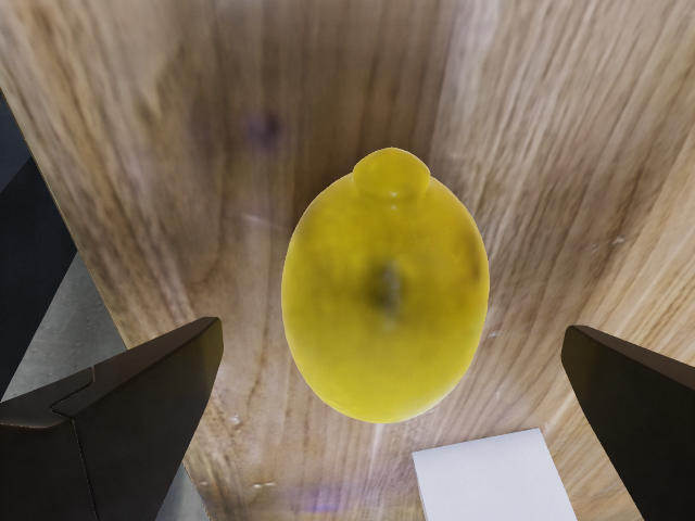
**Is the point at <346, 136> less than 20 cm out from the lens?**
yes

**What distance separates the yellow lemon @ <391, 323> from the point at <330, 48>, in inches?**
2.7 in

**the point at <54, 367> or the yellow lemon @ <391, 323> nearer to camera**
the yellow lemon @ <391, 323>

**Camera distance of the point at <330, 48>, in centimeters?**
10.7 cm

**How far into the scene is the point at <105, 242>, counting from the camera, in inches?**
5.4 in

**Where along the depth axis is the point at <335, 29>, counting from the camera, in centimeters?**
10.4 cm

